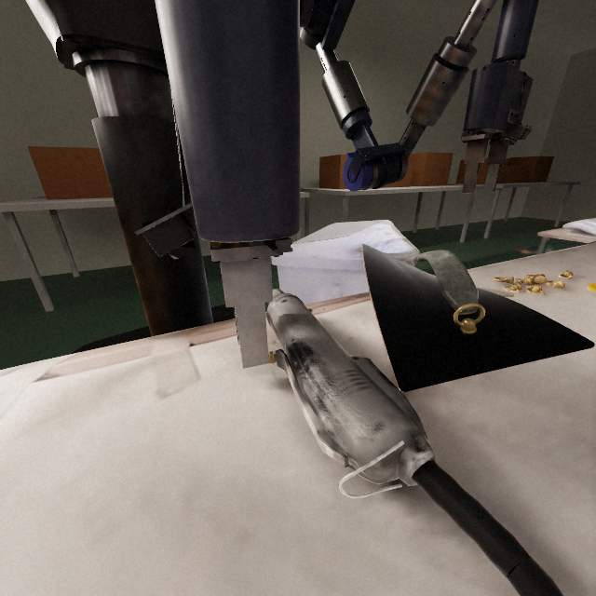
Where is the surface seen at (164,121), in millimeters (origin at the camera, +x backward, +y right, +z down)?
(-510, -253, -334)

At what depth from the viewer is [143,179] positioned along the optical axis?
0.519 m

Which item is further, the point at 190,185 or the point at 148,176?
the point at 148,176

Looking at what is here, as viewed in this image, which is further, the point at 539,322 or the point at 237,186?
the point at 539,322

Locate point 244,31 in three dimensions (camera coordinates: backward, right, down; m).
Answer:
(-0.081, -0.016, -0.080)

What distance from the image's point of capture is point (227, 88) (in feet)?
0.278

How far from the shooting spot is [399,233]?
114.9cm

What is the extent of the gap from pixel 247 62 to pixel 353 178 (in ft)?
1.973

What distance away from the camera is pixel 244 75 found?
85 millimetres

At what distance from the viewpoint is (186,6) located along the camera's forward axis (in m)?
0.078

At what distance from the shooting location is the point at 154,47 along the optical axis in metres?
0.453

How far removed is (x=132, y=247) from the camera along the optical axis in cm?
57.8

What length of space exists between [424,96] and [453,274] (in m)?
0.505

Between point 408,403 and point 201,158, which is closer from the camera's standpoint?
point 201,158

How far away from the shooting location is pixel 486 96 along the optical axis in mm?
414

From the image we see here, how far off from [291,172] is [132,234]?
579mm

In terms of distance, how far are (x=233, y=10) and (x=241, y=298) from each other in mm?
125

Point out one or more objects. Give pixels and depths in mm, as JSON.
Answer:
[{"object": "grey electric screwdriver", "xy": [386, 426], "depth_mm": 116}, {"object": "black leather panel", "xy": [430, 342], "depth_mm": 200}, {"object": "gold ring fitting", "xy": [468, 323], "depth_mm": 189}]
